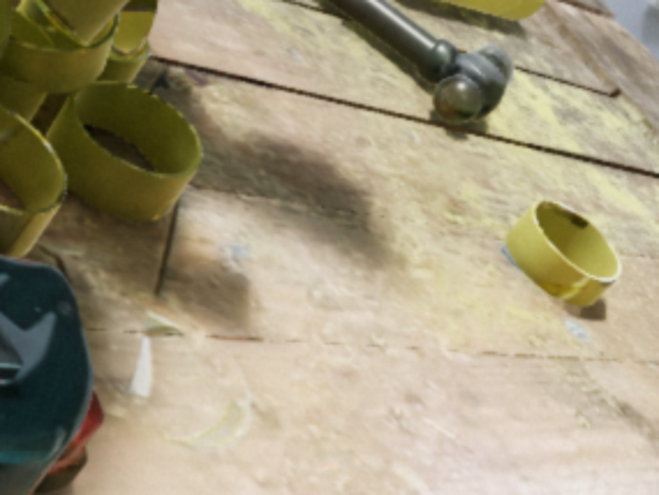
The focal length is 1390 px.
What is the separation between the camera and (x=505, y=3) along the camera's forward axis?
86.4 cm

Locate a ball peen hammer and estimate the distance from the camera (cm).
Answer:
(484,75), 71.8 cm

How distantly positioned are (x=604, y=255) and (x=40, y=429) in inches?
15.24

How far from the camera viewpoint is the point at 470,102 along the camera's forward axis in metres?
0.699

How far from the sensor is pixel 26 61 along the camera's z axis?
1.500ft

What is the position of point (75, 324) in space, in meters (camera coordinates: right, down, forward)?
(-0.068, 0.021, 0.372)

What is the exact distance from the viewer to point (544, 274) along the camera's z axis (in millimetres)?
633

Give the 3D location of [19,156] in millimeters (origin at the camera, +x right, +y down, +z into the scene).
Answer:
(-100, -30, 449)

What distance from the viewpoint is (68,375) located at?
14.00 inches

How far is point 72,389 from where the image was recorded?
353 millimetres

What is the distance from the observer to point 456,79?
700mm

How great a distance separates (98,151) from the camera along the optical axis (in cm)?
46.4
